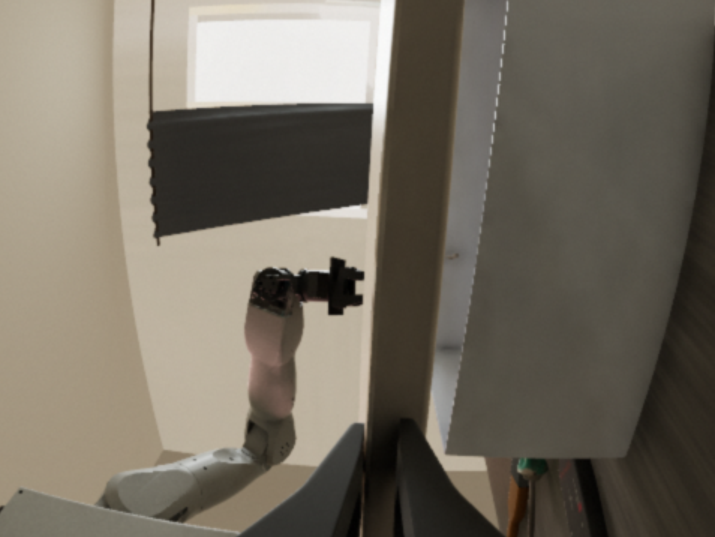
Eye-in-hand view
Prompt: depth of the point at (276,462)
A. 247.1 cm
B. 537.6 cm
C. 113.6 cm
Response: C

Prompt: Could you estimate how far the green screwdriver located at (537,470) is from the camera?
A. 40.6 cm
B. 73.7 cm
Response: A

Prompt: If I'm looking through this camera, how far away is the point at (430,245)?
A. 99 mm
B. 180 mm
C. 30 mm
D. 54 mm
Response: A

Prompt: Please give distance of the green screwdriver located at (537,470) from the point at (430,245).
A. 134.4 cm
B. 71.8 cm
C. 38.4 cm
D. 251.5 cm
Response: C

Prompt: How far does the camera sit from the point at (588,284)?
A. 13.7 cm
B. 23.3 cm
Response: B

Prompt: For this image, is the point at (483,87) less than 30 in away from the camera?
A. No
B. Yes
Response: B

